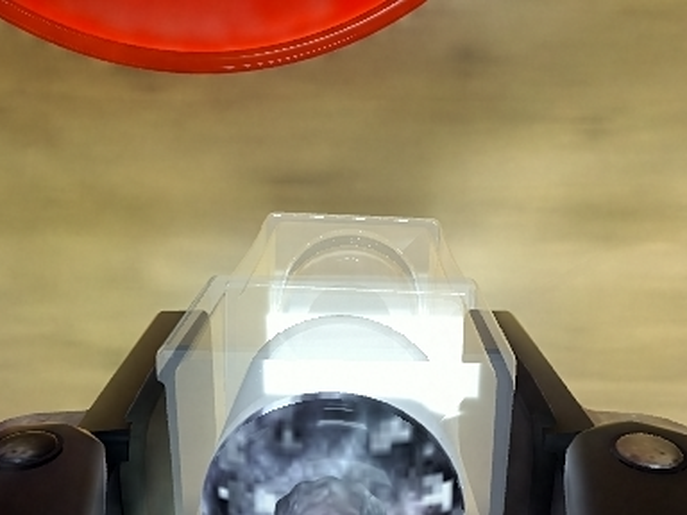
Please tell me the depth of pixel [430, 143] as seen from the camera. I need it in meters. About 0.157 meters
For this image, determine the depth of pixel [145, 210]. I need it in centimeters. About 16.1 centimeters
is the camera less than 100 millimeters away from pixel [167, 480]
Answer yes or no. Yes
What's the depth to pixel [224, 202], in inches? About 6.3 inches
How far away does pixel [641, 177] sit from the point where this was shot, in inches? About 6.2 inches
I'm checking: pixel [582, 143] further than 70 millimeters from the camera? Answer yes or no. Yes
